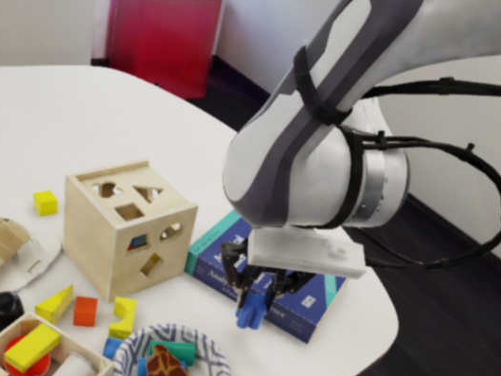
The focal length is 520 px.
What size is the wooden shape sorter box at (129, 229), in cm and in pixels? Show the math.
True span: about 22.2 cm
Opposite edges: (62, 244), (196, 215)
Apparent span = sqrt((196 - 62)^2 + (244 - 215)^2) = 137 px
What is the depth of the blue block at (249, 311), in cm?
73.9
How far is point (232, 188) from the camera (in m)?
0.462
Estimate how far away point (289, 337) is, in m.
0.800
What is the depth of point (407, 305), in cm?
214.3
